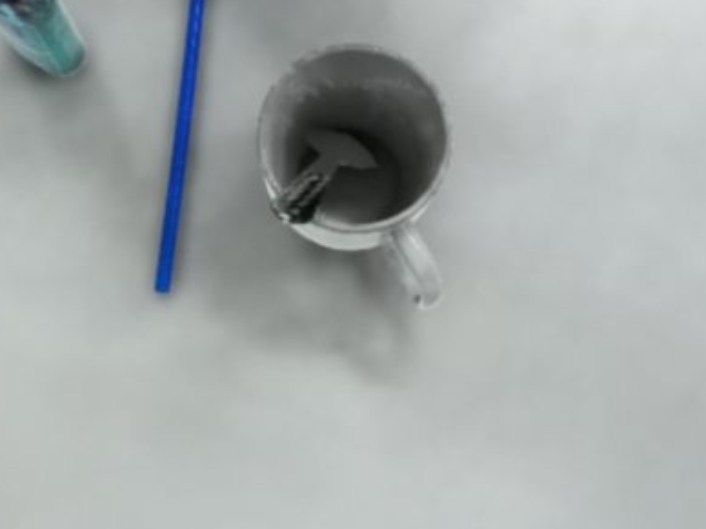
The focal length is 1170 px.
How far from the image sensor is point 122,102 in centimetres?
63.9

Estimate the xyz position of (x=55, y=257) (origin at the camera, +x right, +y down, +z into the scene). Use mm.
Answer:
(-159, -4, 625)

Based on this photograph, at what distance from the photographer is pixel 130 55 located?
2.110ft

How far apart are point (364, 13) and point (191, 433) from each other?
0.815 feet

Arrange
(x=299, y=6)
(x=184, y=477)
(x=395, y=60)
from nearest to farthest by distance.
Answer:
(x=395, y=60) < (x=184, y=477) < (x=299, y=6)

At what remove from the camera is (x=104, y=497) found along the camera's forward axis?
60.7 cm

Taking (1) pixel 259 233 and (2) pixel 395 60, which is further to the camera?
(1) pixel 259 233

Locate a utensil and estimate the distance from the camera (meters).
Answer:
[344, 153], 0.599 meters

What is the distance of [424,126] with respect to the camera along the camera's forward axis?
585 millimetres

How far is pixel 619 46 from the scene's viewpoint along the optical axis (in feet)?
2.144

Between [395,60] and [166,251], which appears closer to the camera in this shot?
[395,60]

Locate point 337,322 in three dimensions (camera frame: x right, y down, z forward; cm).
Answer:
(-0.8, 3.1, 62.5)

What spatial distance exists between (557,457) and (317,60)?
242 millimetres

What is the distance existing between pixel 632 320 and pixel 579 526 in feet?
0.364

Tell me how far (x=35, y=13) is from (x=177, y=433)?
8.84 inches

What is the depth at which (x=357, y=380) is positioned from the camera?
621 mm

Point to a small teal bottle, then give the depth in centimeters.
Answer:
[48, 46], 59.1 centimeters

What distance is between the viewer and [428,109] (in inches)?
22.18

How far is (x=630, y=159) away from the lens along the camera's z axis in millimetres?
644
